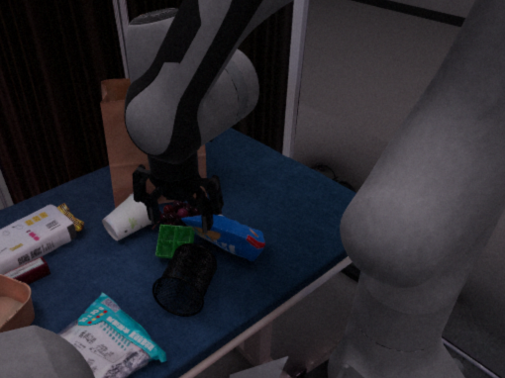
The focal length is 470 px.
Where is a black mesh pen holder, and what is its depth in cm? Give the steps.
Pixel: (187, 253)
Edges: (167, 267), (205, 292)
Size in the image = √((205 − 167)² + (292 − 267)²) = 45 px
Physical size ≈ 7.7 cm
Distance = focal length × physical size ÷ size in the image = 470 × 7.7 ÷ 45 = 80.4 cm
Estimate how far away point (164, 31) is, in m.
0.551
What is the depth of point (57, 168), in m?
1.362
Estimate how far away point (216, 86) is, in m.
0.519
